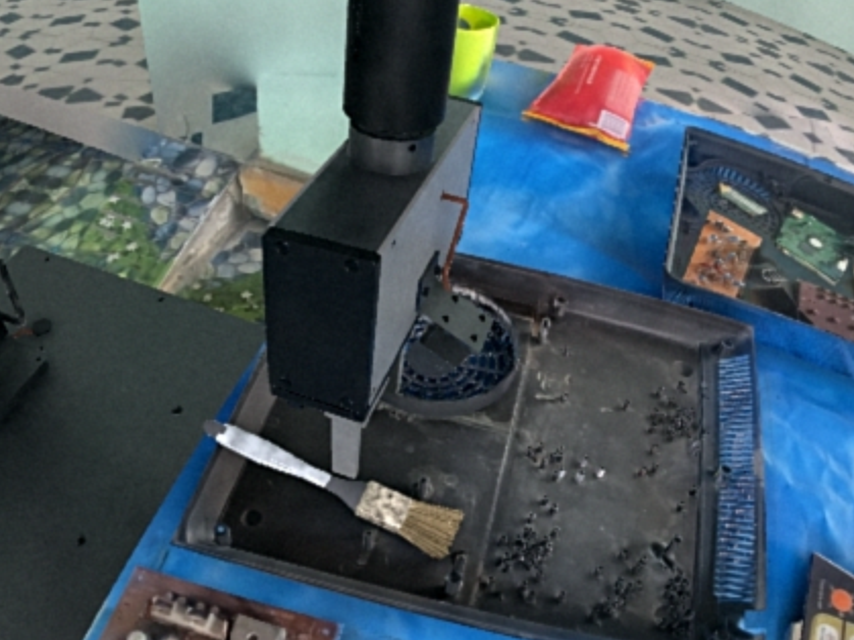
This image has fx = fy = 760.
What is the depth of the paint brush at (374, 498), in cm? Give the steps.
Actual span ≈ 16.0 cm
Endpoints: (226, 424), (454, 538)
Span in pixels = √((454 − 226)² + (538 − 424)²) = 255 px
Distance = focal length × actual span / span in pixels = 760 × 16.0 / 255 = 47.7 cm
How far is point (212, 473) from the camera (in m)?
0.472
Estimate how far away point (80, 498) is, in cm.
76.4
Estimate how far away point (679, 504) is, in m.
0.483
